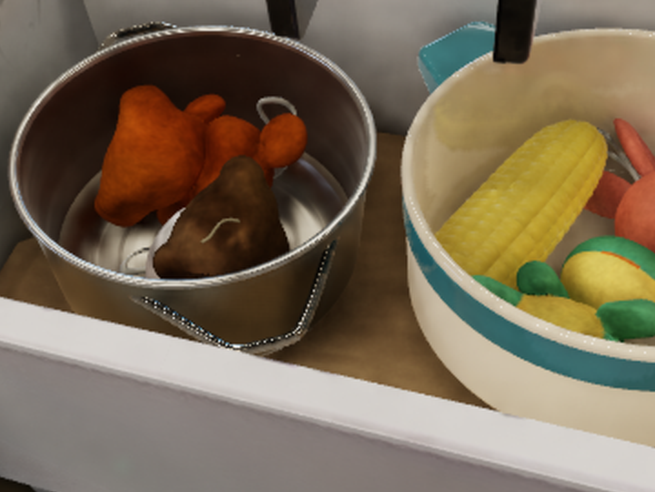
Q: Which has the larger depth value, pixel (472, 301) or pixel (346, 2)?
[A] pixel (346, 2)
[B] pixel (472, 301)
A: A
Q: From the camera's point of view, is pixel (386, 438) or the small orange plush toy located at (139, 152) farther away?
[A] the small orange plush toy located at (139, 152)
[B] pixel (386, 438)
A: A
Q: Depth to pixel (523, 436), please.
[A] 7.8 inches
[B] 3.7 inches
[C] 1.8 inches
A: A
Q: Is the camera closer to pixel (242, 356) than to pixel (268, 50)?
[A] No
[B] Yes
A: B
